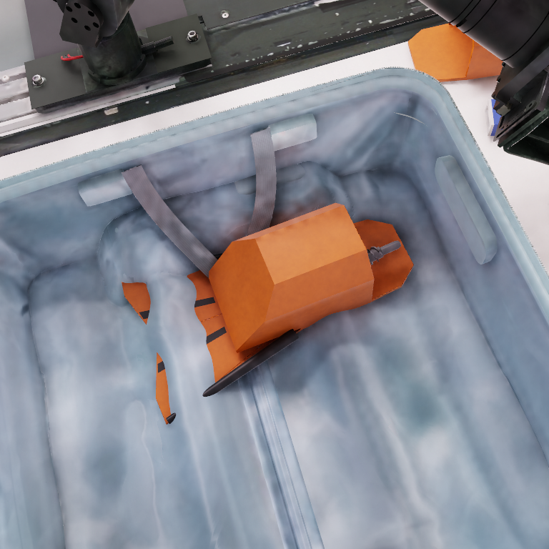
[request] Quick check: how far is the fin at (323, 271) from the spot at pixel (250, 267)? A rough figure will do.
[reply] 6 cm
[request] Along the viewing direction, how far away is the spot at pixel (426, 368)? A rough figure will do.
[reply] 56 cm
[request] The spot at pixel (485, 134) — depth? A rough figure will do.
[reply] 67 cm
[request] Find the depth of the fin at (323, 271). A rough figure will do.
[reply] 52 cm
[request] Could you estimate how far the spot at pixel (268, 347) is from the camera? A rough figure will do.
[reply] 56 cm
